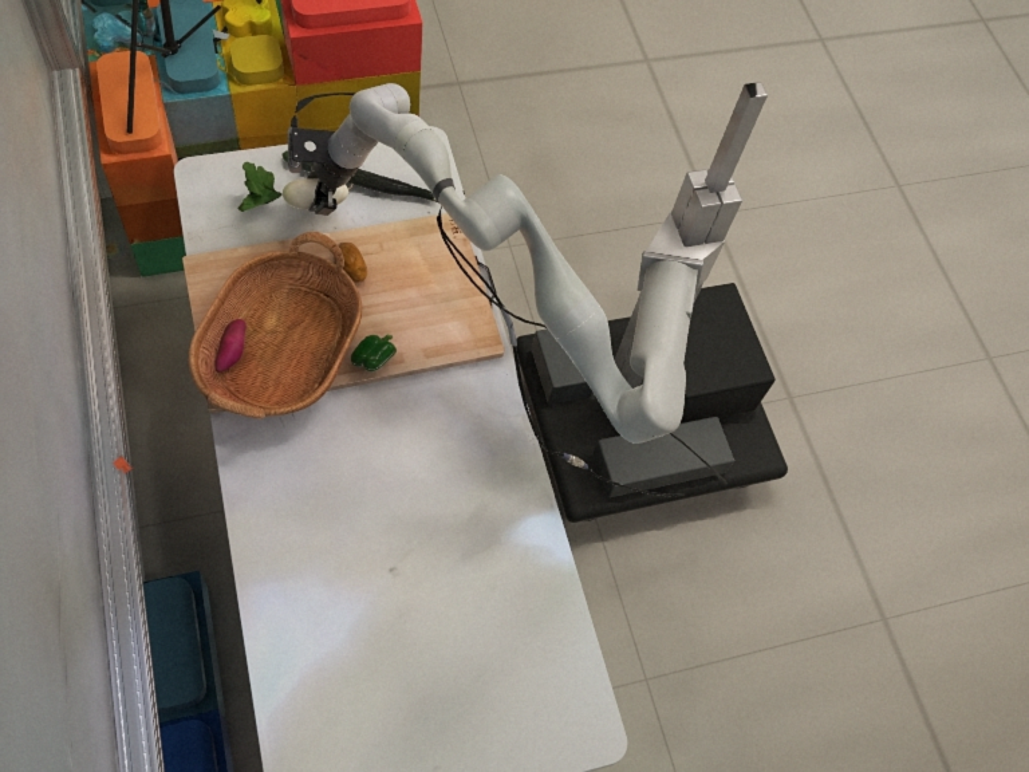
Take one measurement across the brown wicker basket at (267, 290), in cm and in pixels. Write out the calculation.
Physical size: about 28.1 cm
Edge pixels: (220, 289), (341, 364)
Size in pixels = sqrt((341 - 220)^2 + (364 - 289)^2) = 142 px
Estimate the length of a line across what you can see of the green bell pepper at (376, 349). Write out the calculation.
Physical size: about 9.1 cm
Edge pixels: (357, 367), (392, 335)
Size in pixels = sqrt((392 - 357)^2 + (367 - 335)^2) = 47 px
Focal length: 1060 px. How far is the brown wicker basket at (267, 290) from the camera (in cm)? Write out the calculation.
Depth = focal length * physical size / size in pixels = 1060 * 28.1 / 142 = 209.8 cm
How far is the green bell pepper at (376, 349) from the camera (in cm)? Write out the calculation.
Depth = focal length * physical size / size in pixels = 1060 * 9.1 / 47 = 205.2 cm
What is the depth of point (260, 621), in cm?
179.9
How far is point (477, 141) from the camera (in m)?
3.07
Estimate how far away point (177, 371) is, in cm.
262.1
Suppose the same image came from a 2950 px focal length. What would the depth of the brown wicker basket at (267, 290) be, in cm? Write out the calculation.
Depth = focal length * physical size / size in pixels = 2950 * 28.1 / 142 = 583.8 cm
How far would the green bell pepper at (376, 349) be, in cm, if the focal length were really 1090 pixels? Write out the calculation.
Depth = focal length * physical size / size in pixels = 1090 * 9.1 / 47 = 211.0 cm
